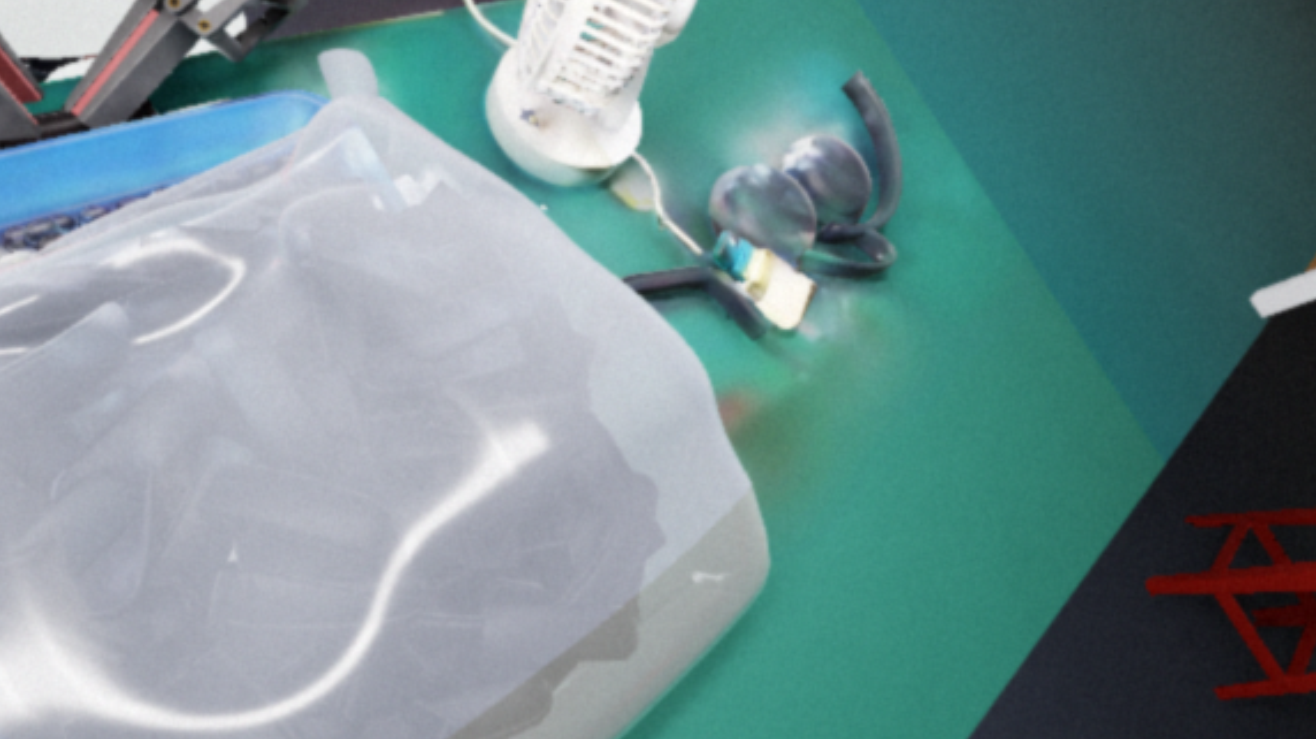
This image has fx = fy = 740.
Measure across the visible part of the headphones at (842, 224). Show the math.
True size ≈ 13.6 cm
Edge pixels: (786, 151), (880, 273)
Apparent size = √((880 − 786)² + (273 − 151)²) = 154 px
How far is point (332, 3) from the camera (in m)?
1.386
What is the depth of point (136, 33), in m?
0.394
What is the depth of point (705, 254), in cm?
59.4
